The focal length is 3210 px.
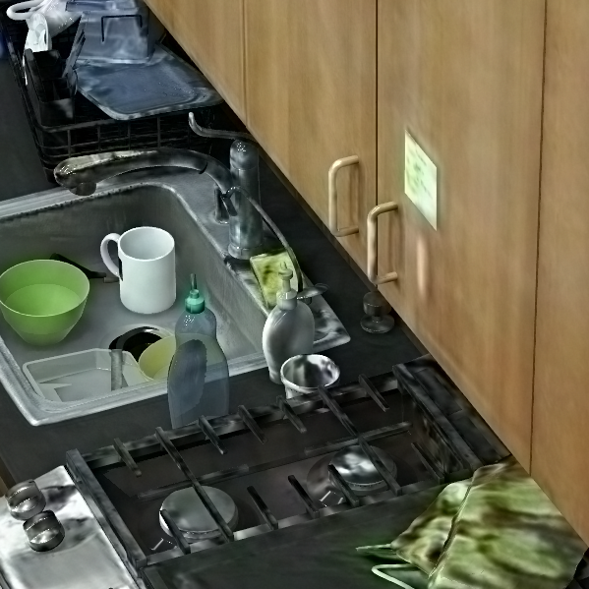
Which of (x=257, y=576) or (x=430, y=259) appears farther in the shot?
(x=257, y=576)

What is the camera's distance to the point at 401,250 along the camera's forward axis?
11.933 feet

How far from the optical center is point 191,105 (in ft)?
15.640

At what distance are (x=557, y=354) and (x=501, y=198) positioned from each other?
174mm

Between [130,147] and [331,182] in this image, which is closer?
[331,182]

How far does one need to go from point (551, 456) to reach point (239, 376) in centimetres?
113.4

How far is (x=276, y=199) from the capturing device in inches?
190.03

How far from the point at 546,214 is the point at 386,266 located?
1.583 ft

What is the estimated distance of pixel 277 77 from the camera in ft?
12.731

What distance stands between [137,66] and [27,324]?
46.5cm

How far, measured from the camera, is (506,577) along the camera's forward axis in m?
3.877

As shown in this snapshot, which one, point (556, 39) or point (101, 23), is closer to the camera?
point (556, 39)

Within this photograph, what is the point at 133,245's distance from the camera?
15.781ft

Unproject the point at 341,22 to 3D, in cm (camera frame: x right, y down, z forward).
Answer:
(5.4, -30.9, 363.6)

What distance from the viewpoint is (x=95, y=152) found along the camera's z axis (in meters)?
4.908

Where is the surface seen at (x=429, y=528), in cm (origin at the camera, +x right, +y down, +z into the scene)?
(16.7, 29.1, 399.1)

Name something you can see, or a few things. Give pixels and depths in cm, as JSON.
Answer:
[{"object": "stove", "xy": [219, 424], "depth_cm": 421.3}, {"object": "cabinet door", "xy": [462, 99], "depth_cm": 336.5}, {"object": "translucent tub", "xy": [83, 364], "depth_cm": 468.3}]

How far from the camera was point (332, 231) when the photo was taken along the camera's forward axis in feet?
12.258
